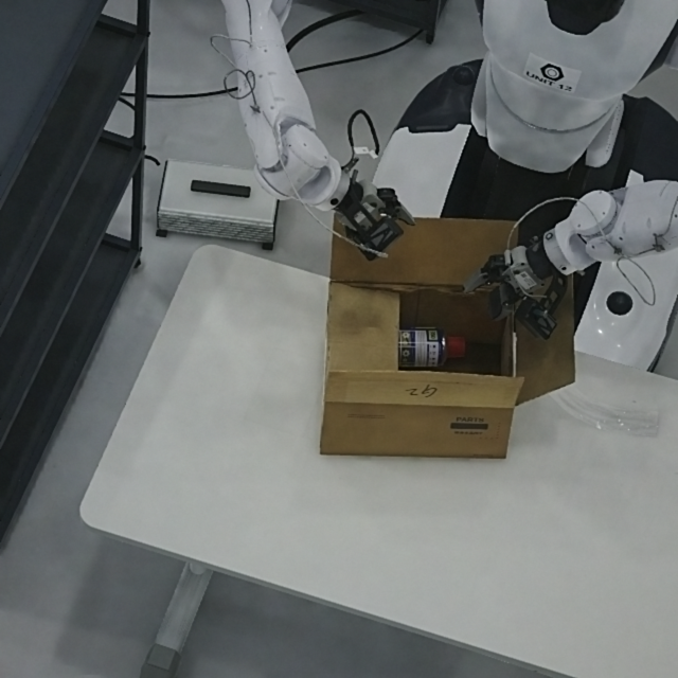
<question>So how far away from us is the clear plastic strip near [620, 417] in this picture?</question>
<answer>approximately 4.36 meters</answer>
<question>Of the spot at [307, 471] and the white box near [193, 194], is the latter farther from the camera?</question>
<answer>yes</answer>
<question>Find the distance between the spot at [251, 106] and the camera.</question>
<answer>approximately 3.97 meters</answer>
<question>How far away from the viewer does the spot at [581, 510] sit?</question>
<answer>approximately 4.26 meters</answer>
